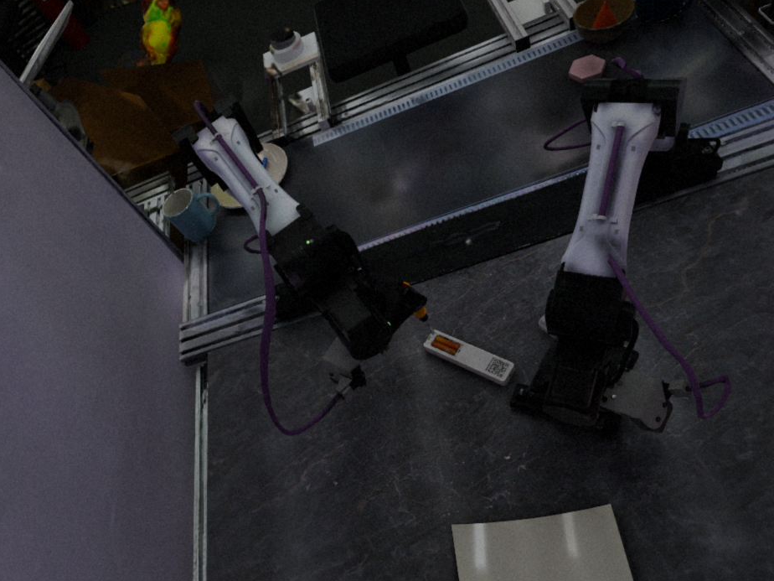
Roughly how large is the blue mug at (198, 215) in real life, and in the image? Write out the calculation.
Actual size ≈ 11.9 cm
Opposite edges: (174, 191), (213, 230)
Size in the image = sqrt((213 - 174)^2 + (230 - 191)^2) = 55 px
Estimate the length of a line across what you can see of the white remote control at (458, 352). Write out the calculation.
Actual size ≈ 15.2 cm
Opposite edges: (427, 339), (511, 375)
Size in the image = sqrt((511 - 427)^2 + (375 - 339)^2) = 91 px
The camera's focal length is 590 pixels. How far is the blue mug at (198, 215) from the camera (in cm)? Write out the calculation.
Depth = focal length * actual size / size in the image = 590 * 11.9 / 55 = 127.7 cm
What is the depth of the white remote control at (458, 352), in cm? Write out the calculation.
Depth = focal length * actual size / size in the image = 590 * 15.2 / 91 = 98.5 cm
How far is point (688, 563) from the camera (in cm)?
71.9
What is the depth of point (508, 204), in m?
1.095
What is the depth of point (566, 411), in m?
0.643
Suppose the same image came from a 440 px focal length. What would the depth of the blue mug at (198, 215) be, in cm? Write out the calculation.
Depth = focal length * actual size / size in the image = 440 * 11.9 / 55 = 95.2 cm
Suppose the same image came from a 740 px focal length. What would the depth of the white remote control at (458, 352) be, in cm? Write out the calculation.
Depth = focal length * actual size / size in the image = 740 * 15.2 / 91 = 123.6 cm
